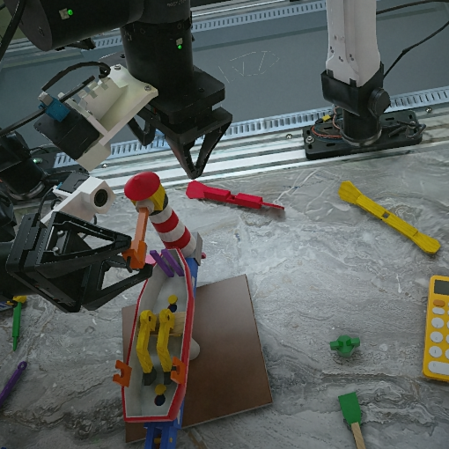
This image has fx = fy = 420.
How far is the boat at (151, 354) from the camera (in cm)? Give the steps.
Actual size ≈ 18.9 cm
Endpoints: (145, 421), (163, 249)
Apparent size = √((163 − 145)² + (421 − 249)²) = 173 px
Distance = focal length × actual size / apparent size = 420 × 18.9 / 173 = 45.9 cm
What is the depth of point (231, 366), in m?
0.559
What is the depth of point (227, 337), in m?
0.581
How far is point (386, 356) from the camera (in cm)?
55.1
